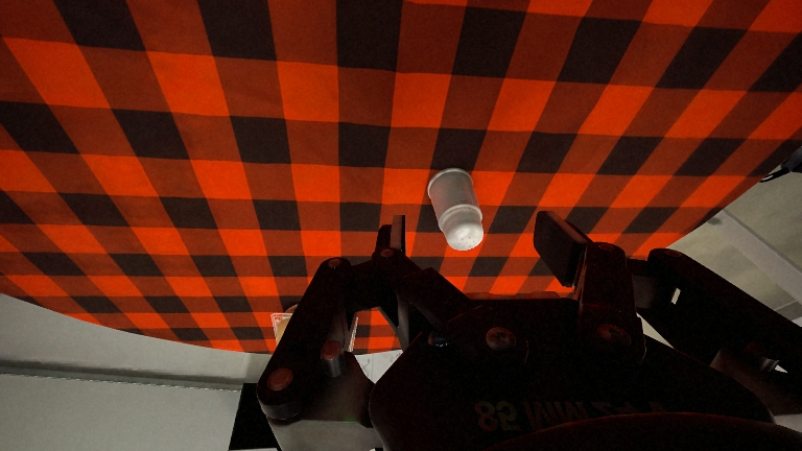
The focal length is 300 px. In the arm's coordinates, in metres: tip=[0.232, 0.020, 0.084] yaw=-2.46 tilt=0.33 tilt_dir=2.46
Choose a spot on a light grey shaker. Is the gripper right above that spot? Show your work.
Light grey shaker: pixel (455, 187)
Where the gripper would land: (437, 129)
Gap right in the image ≈ 0.013 m
Gap up in the image ≈ -0.040 m
Image right, in the arm's axes = (cos(yaw), sin(yaw)) = (cos(-2.46), sin(-2.46)) = (-0.777, -0.630)
Image up, in the arm's axes = (-sin(yaw), cos(yaw)) = (0.630, -0.777)
Move = gap right × image right + gap up × image up = 0.013 × (-0.777, -0.630) + (-0.040) × (0.630, -0.777) = (-0.035, 0.023) m
Goal = tip + move = (0.232, 0.020) + (-0.035, 0.023) = (0.197, 0.043) m
Length of the move = √((-0.035)² + 0.023²) = 0.042 m
Lined up (within 0.02 m)? 0.042 ≥ 0.02, so no
